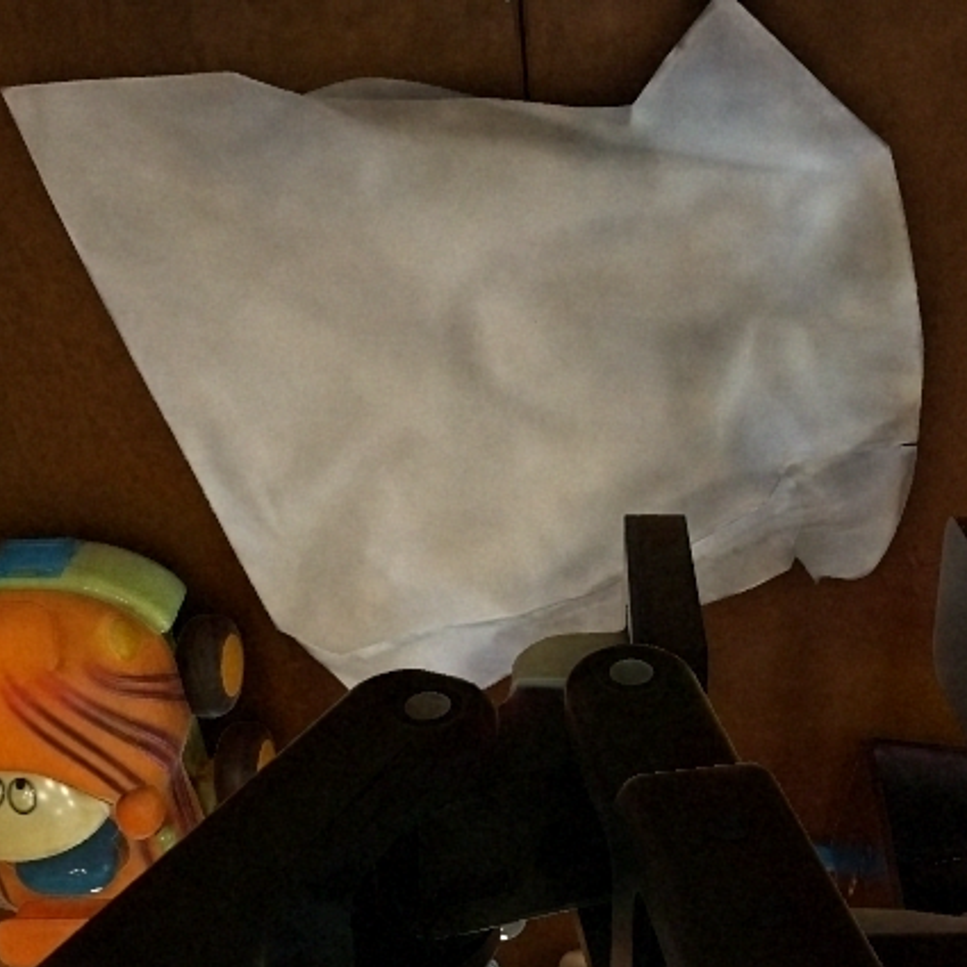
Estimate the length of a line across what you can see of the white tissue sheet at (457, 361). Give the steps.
Physical span ~ 19.5 cm
Edges: (154, 398), (918, 305)
Apparent span = sqrt((918 - 154)**2 + (398 - 305)**2) = 770 px
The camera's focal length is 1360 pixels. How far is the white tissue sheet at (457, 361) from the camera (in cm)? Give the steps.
Distance = focal length * physical span / apparent span = 1360 * 19.5 / 770 = 34.4 cm
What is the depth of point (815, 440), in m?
0.35
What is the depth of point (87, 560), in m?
0.37
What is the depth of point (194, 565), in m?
0.39
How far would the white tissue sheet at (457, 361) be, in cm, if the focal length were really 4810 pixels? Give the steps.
Distance = focal length * physical span / apparent span = 4810 * 19.5 / 770 = 121.8 cm
